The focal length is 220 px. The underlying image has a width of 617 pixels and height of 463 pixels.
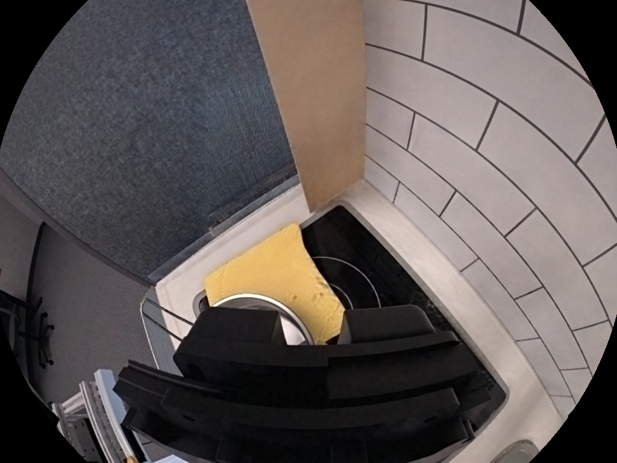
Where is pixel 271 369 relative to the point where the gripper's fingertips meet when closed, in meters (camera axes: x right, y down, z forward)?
(-0.009, -0.057, -0.112)

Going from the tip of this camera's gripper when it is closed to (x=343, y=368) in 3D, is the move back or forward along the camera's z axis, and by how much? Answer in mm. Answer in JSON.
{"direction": "back", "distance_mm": 112}

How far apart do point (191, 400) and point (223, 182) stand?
0.368 meters

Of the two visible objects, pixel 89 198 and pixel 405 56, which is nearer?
pixel 405 56

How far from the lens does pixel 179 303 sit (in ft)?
0.660

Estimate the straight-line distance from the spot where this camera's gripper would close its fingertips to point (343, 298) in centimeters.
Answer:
4.9

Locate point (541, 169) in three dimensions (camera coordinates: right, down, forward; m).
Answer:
(0.118, -0.031, 0.063)

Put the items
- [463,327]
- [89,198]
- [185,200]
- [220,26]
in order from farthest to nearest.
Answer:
[185,200], [89,198], [220,26], [463,327]

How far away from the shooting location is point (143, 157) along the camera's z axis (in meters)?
0.236

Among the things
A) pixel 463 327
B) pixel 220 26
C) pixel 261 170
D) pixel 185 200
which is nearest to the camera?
pixel 463 327

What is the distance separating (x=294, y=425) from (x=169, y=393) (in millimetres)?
21

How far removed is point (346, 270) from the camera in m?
0.189

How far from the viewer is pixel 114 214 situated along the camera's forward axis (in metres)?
0.252

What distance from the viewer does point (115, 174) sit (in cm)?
22.1

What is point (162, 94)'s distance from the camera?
198 millimetres

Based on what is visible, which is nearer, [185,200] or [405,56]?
[405,56]

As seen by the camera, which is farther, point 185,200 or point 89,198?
point 185,200

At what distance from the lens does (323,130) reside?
0.155 meters

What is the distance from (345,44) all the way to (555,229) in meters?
0.170

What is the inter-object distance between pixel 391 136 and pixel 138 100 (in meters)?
0.294

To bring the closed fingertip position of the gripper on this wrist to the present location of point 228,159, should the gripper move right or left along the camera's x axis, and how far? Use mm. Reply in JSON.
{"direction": "left", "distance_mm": 133}

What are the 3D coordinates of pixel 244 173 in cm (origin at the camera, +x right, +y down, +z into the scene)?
(-11.2, -10.1, 36.4)

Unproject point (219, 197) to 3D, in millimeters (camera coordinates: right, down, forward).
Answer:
(-158, -60, 367)

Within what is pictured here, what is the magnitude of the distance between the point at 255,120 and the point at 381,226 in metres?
0.249

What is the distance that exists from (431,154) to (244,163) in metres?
0.299

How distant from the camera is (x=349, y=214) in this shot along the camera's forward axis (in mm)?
215

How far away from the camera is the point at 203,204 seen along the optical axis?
356 millimetres
